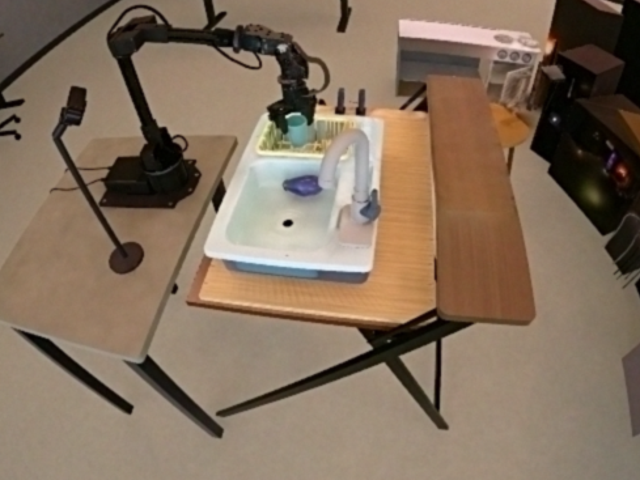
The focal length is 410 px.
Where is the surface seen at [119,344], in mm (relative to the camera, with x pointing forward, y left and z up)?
(622, 341, -177)

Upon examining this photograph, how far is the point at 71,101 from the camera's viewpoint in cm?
47.0

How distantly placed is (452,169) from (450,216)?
0.382 ft

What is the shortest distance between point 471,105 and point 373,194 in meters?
0.435

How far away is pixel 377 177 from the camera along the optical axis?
69.9 cm

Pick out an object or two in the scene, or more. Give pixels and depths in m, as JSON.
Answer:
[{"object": "faucet spout", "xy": [338, 147], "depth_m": 0.472}, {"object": "purple eggplant", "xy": [312, 186], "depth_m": 0.722}, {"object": "yellow dish rack", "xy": [266, 152], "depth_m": 0.749}, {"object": "teal cup", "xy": [297, 130], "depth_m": 0.733}]

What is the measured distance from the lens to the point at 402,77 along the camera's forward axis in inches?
92.13

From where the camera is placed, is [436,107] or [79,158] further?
[79,158]

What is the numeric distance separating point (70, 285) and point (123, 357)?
0.220 m

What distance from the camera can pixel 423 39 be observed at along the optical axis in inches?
82.57

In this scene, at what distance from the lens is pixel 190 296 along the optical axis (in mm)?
673

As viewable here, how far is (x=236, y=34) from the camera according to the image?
0.586 m

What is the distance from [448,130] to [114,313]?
722 millimetres

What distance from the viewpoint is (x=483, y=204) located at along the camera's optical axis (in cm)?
62.9

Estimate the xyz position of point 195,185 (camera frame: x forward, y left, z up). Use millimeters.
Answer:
(865, 273, 122)

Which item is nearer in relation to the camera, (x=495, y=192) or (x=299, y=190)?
(x=495, y=192)

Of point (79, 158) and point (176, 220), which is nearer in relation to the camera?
point (176, 220)

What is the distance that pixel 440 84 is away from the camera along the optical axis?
88.6cm
